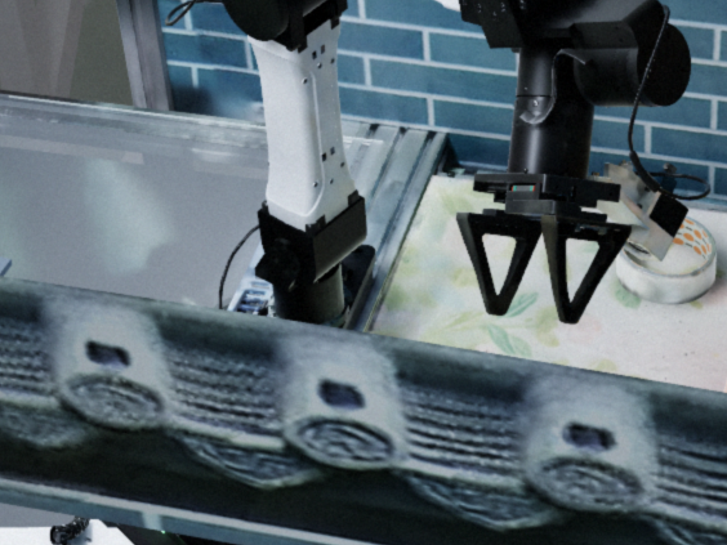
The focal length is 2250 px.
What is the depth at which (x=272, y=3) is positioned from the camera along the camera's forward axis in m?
1.716

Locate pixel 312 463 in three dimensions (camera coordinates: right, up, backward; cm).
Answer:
(-1.7, -6.2, -73.5)

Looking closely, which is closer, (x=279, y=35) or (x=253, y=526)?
(x=253, y=526)

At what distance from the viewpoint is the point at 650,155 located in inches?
85.96

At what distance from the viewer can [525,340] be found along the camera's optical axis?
6.587ft

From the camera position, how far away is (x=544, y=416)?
68.7 cm

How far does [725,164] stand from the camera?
216.5 centimetres

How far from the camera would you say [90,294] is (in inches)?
27.95

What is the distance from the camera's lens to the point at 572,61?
5.179 feet

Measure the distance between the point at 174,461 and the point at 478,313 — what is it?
129.5 centimetres

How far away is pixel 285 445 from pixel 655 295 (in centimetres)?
132.5

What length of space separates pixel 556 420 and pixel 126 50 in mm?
1631

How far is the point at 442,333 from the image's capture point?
202.3 centimetres

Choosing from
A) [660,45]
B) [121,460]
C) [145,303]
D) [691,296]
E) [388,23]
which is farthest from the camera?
[388,23]

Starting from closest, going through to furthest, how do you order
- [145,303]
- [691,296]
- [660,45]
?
[145,303]
[660,45]
[691,296]

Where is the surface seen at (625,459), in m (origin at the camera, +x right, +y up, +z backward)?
(0.080, -0.057, -0.689)

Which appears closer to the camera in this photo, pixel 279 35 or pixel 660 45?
pixel 660 45

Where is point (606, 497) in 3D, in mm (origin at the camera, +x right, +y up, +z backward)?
(76, -70, -704)

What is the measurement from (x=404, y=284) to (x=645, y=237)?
18.98 inches

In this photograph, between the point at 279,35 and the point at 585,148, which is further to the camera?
the point at 279,35

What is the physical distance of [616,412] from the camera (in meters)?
0.677

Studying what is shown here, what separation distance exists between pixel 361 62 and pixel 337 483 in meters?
1.497
